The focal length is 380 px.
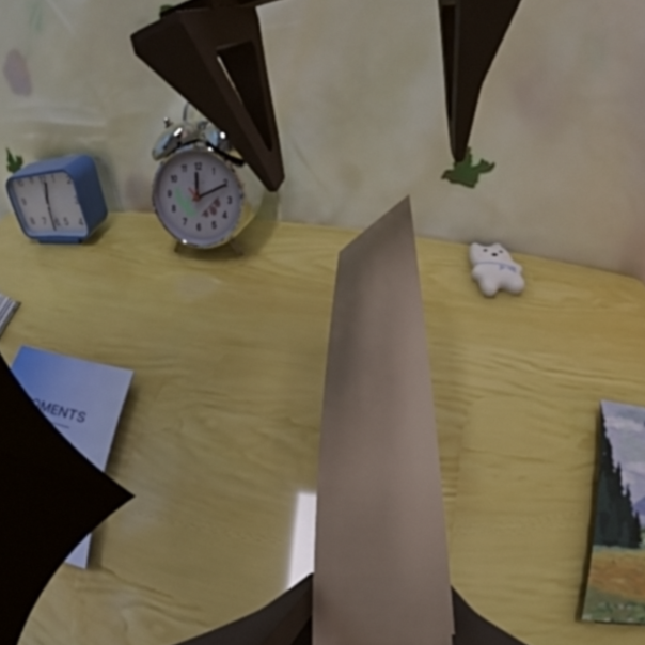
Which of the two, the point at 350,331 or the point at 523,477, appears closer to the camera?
the point at 350,331

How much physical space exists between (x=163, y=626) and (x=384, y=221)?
263 millimetres

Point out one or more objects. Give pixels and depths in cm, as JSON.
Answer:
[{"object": "silver twin bell alarm clock", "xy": [198, 181], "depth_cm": 33.6}, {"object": "small white plush bear", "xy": [497, 271], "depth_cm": 34.4}, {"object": "hay time book", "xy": [644, 580], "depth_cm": 13.9}, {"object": "blue alarm clock", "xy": [62, 194], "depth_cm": 38.1}]

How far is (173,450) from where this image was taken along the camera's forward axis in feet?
0.828

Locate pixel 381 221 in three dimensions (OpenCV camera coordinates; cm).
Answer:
(2.6, -4.6, 17.0)

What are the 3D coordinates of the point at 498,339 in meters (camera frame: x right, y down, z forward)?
(0.153, 0.015, 0.310)

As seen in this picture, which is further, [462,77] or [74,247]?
[74,247]

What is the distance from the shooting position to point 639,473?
0.191 meters

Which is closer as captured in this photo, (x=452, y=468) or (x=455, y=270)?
(x=452, y=468)

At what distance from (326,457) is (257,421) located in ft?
0.525

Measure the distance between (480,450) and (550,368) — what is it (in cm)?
10.7

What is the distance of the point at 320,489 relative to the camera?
0.112 m

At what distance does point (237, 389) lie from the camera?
0.938 ft

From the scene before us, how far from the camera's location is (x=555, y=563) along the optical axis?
181 mm

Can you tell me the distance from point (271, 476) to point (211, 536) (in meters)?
0.058

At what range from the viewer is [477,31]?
77mm

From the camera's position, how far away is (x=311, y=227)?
1.385ft

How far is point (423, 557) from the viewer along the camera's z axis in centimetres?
7.1
